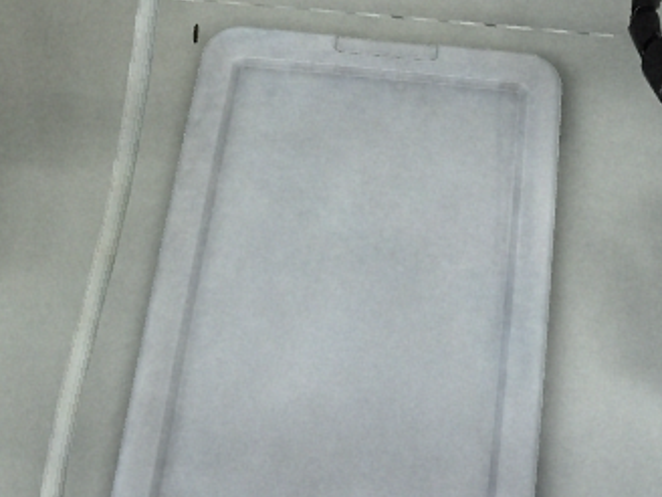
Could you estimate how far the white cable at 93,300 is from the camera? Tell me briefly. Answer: 780mm or so.
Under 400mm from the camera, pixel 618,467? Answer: No.
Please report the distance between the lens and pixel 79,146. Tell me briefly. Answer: That's 946mm.
